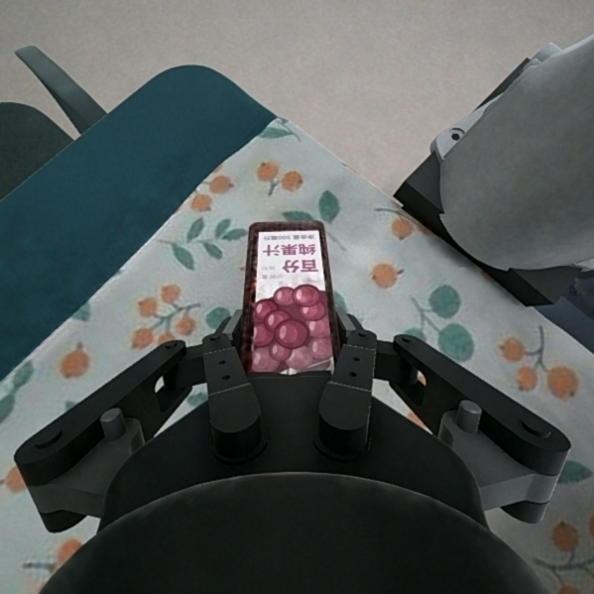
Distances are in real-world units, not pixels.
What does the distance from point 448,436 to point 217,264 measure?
0.708 ft

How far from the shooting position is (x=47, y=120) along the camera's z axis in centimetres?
55.2

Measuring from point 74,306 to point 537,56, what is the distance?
462 millimetres

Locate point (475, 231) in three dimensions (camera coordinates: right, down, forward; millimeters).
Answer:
(153, -57, 205)

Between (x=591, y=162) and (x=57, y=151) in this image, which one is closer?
(x=591, y=162)

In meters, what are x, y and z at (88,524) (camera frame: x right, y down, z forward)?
(-0.177, 0.191, 0.197)

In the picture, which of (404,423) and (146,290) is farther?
(146,290)

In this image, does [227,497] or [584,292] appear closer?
[227,497]

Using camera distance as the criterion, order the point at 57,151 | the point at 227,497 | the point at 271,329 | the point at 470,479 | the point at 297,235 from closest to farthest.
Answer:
the point at 227,497
the point at 470,479
the point at 271,329
the point at 297,235
the point at 57,151

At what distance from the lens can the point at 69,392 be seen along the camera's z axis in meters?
0.21

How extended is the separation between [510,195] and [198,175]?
27.8 centimetres

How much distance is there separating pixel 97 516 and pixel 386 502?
74mm

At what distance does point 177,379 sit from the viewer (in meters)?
0.10

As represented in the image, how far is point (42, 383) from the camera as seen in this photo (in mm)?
209

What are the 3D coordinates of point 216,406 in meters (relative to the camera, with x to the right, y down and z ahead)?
(-0.021, 0.028, 0.059)

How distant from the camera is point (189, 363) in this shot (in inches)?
4.04

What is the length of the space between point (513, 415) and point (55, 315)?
332 millimetres

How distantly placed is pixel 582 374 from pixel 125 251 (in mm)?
456

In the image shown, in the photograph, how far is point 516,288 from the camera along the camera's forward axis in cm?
22.9

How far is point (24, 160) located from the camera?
20.80 inches

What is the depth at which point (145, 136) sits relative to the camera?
247 millimetres

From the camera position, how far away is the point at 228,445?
5.3 centimetres

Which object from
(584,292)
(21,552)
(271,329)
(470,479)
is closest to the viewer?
(470,479)
